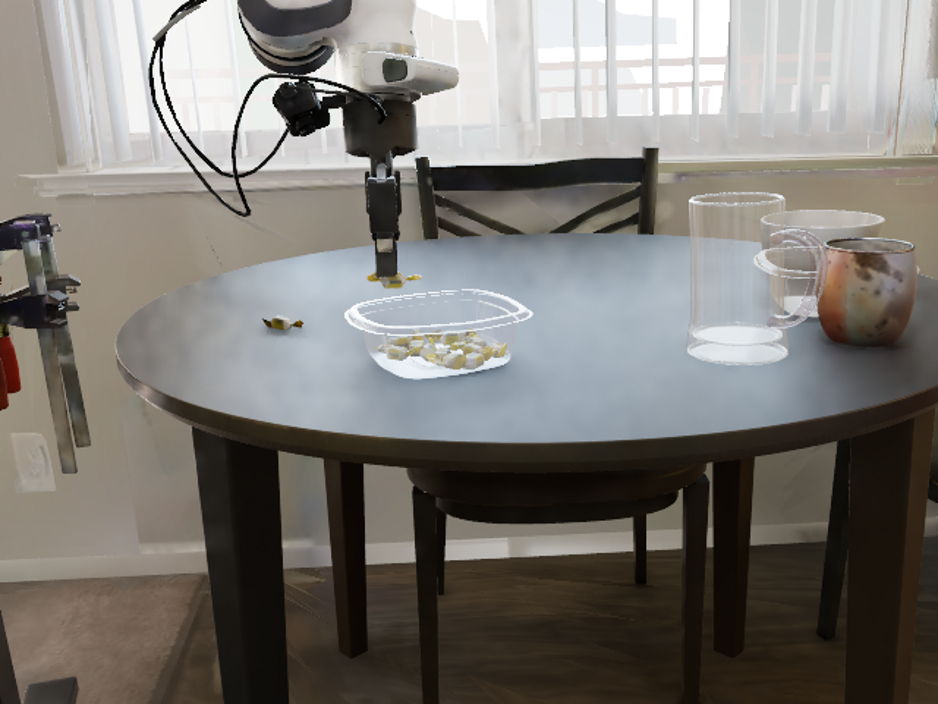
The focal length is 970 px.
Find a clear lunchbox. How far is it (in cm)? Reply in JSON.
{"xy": [460, 348], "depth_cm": 92.2}
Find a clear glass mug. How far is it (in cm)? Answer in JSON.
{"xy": [736, 260], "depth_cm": 91.7}
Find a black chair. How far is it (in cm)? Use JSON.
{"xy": [453, 495], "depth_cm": 147.3}
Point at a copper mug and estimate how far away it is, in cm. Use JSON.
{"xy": [865, 275], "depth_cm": 95.7}
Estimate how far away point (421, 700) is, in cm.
164.6
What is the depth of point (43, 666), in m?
1.78
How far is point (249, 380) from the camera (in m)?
0.95
